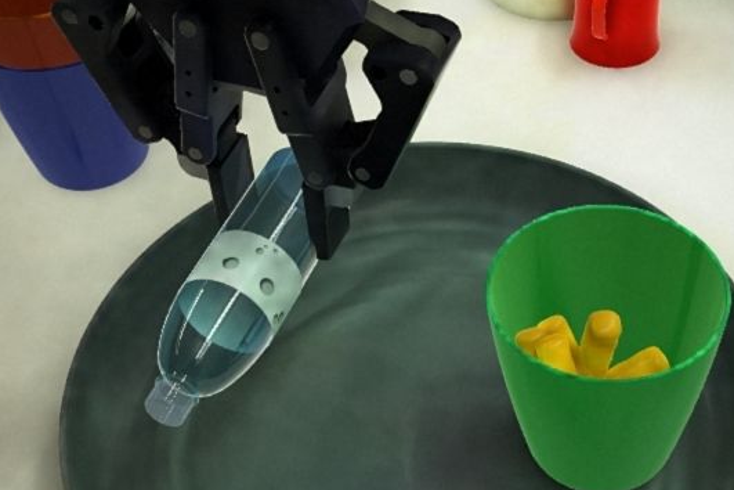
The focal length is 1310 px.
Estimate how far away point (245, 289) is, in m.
0.44
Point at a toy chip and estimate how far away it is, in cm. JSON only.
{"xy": [592, 342], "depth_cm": 44.1}
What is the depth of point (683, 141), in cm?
60.2
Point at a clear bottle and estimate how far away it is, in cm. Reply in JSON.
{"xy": [202, 335], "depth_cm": 42.9}
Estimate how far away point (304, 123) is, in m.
0.42
